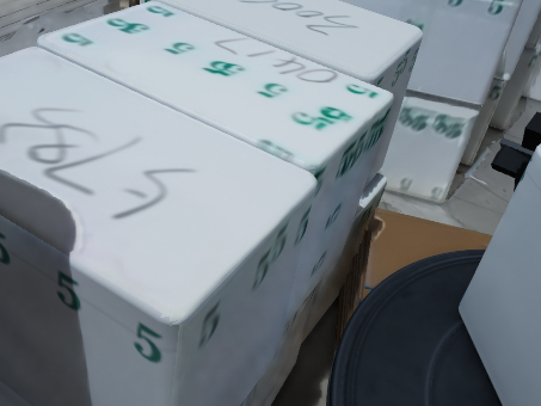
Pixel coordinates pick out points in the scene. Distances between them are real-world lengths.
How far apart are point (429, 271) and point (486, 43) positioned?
1.230ft

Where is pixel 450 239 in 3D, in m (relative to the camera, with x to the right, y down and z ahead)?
(0.188, 0.038, 0.606)

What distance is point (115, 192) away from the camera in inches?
12.35

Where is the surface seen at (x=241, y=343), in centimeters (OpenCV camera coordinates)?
(-1.7, 8.5, 35.5)

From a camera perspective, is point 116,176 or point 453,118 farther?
point 453,118

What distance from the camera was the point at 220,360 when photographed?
33.1 cm

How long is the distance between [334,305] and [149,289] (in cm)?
50.3

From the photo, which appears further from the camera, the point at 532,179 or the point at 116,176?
the point at 532,179

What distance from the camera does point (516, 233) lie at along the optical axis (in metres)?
0.422

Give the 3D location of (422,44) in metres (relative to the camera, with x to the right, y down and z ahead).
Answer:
(0.206, -0.215, 0.778)

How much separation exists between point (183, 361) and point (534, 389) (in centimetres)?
25.7

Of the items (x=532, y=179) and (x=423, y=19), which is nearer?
(x=532, y=179)

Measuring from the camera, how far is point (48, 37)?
441 millimetres

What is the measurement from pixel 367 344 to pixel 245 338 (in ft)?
0.490

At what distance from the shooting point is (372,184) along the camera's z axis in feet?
2.117

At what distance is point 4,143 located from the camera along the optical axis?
33.3 centimetres

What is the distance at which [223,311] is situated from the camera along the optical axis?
30.0 centimetres

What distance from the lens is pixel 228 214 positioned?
314 millimetres

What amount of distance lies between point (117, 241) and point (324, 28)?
0.335m

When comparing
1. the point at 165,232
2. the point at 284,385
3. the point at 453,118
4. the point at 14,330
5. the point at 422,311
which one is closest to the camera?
the point at 165,232

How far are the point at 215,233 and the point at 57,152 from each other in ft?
0.363

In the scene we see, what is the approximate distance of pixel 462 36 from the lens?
759mm

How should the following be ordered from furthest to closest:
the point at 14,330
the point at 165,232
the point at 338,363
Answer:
the point at 338,363
the point at 14,330
the point at 165,232
